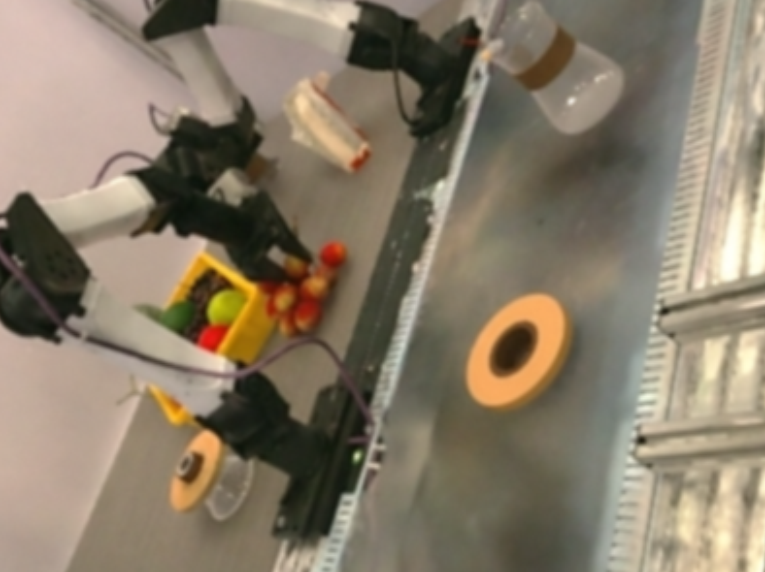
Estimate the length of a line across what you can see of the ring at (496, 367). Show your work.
True size ~ 11.8 cm
Edges: (484, 405), (554, 300)
Apparent size = sqrt((554 - 484)**2 + (405 - 300)**2) = 126 px
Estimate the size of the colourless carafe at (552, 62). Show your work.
True size ~ 14.8 cm
Edges: (508, 18), (605, 115)
Apparent size = sqrt((605 - 508)**2 + (115 - 18)**2) = 137 px
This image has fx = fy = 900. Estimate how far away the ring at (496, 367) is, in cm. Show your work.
Depth = focal length * true size / apparent size = 900 * 11.8 / 126 = 84.3 cm
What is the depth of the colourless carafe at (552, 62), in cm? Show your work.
Depth = focal length * true size / apparent size = 900 * 14.8 / 137 = 97.2 cm
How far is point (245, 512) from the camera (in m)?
1.199
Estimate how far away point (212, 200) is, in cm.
118.7
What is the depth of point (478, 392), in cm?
87.1
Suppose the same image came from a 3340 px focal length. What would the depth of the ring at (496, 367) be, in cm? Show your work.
Depth = focal length * true size / apparent size = 3340 * 11.8 / 126 = 312.8 cm
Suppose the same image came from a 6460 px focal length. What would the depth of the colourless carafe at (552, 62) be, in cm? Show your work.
Depth = focal length * true size / apparent size = 6460 * 14.8 / 137 = 697.9 cm
